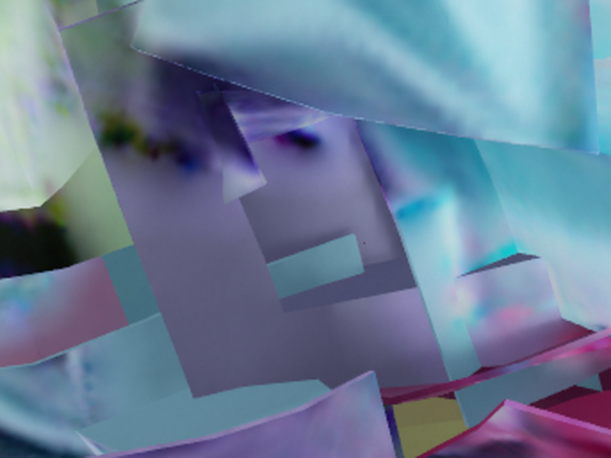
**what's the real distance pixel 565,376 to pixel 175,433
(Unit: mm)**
The distance is about 44 mm.

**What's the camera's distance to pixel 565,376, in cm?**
About 14.8 cm.

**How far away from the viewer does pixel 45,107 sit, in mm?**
130 mm or so.

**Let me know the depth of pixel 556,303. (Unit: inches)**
About 5.6 in.

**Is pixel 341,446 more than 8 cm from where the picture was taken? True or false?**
true

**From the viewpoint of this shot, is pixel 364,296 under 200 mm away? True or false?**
true

